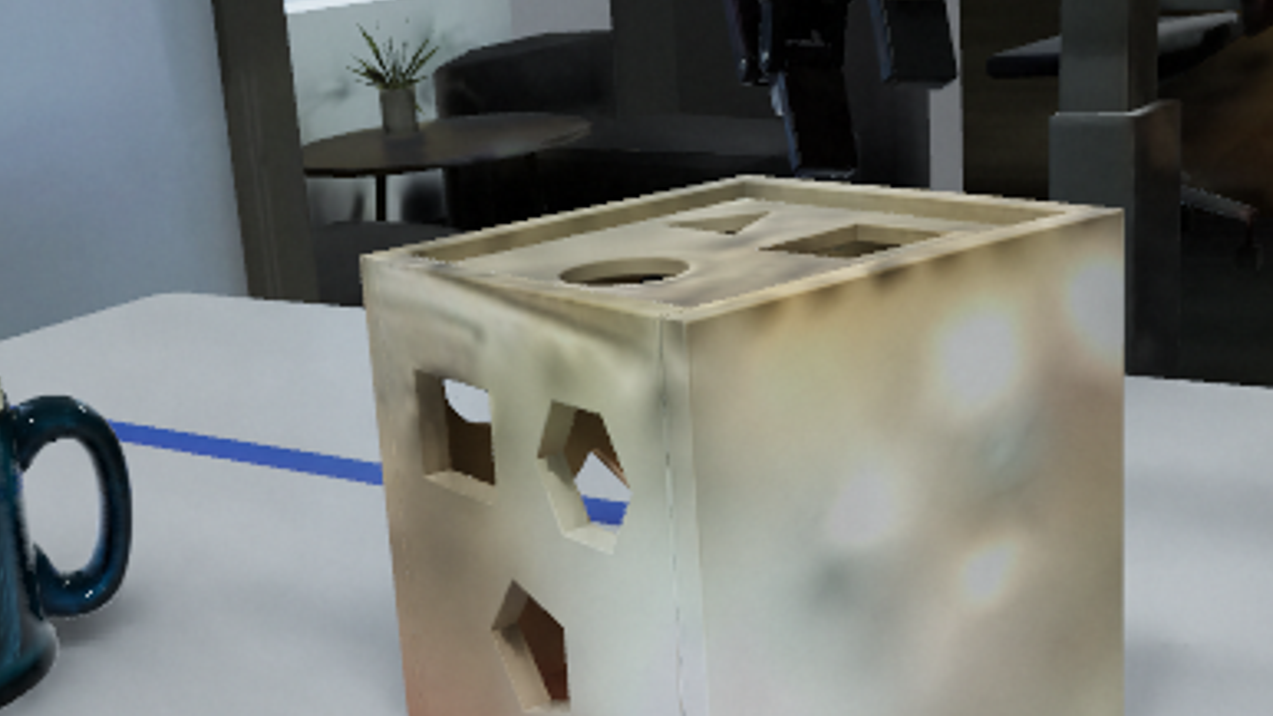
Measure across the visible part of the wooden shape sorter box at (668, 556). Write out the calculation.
Actual size: about 19.7 cm
Endpoints: (392, 585), (1124, 510)
Apparent size = sqrt((1124 - 392)^2 + (585 - 510)^2) = 736 px
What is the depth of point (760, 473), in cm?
39.0
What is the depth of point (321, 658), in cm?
57.3
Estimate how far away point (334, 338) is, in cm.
100.7
